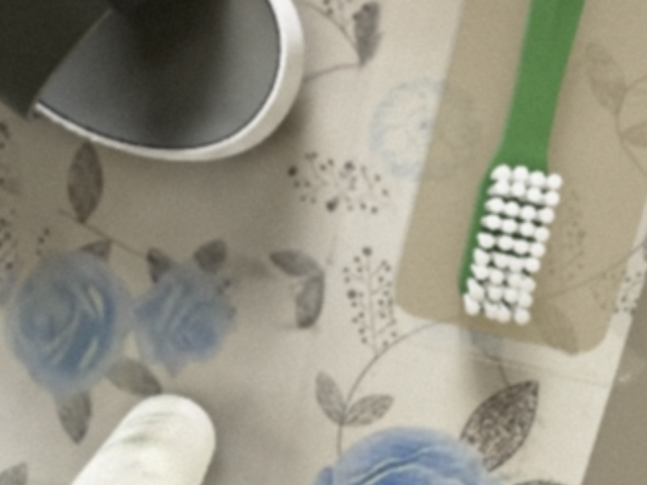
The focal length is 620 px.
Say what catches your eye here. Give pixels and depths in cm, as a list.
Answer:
- green scrub brush [530, 126]: 26.3 cm
- white bottle [163, 431]: 25.1 cm

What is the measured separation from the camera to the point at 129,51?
10.00 inches

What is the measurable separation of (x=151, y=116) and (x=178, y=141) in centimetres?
1.6

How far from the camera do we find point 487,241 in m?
0.25

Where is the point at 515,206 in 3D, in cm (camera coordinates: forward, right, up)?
(25.2, 8.0, 1.5)

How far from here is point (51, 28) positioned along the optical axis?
20.7 centimetres

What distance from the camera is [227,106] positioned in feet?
0.81

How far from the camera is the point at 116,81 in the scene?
9.99 inches

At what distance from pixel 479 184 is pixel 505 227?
0.089 feet

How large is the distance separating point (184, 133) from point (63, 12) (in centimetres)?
5.9

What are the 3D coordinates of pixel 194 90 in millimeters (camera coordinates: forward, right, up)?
(250, -50, 60)

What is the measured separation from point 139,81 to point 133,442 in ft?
0.46

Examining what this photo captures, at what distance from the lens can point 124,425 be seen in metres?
0.26

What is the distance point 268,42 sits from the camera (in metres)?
0.24

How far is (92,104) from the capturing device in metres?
0.25
